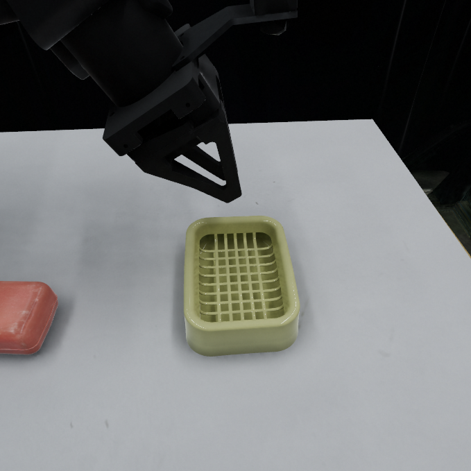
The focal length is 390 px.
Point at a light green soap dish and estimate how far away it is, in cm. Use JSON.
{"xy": [286, 325], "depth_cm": 27.7}
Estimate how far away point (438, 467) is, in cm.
24.7
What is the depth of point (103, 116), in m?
1.40
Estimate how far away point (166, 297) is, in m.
0.33
